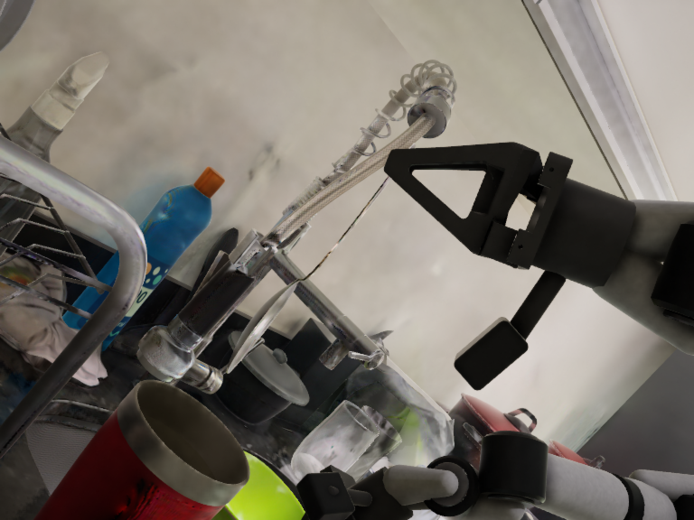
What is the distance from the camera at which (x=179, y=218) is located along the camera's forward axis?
2.893 ft

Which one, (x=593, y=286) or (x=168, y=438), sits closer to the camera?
(x=593, y=286)

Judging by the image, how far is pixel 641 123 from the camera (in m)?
0.684

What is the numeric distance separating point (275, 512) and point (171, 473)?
492mm

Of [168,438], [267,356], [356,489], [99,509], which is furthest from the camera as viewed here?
[267,356]

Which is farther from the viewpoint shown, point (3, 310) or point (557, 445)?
point (557, 445)

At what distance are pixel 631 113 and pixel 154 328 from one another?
45.9 cm

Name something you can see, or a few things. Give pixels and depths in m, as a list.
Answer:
- grey pot lid (287, 381): 1.083 m
- chrome tap (228, 280): 0.675 m
- drinking glass (339, 437): 1.045 m
- wire dish rack (13, 427): 0.459 m

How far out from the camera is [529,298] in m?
0.469

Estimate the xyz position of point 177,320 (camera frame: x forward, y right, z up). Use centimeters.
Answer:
(68.3, -14.9, -5.4)

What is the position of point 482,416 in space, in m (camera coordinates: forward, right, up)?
(1.423, 0.249, -0.287)

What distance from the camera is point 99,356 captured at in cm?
88.4

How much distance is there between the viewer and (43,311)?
2.736ft

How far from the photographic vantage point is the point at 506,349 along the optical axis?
454mm

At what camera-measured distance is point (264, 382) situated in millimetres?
1042

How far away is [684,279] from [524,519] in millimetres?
753

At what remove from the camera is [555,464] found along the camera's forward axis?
0.759m

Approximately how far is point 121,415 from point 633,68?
1.537ft
